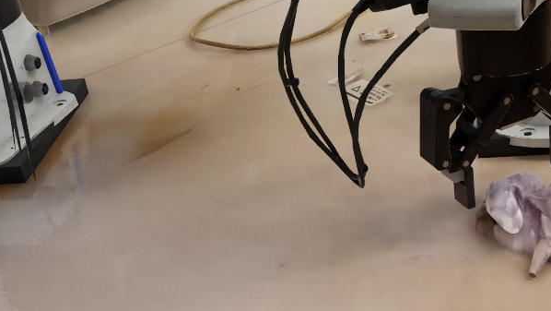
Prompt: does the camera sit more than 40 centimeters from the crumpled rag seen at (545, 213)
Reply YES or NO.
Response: YES.

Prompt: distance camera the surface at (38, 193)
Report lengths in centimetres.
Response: Roughly 103.5 centimeters.

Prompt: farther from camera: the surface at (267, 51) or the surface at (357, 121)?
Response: The surface at (267, 51).

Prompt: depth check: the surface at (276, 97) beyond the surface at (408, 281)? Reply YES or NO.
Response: YES.

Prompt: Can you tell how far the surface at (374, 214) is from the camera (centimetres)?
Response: Roughly 90.8 centimeters.

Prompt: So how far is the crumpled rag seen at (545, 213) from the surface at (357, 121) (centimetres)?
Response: Roughly 16.5 centimeters.

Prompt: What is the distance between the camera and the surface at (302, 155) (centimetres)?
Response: Roughly 102.2 centimeters.

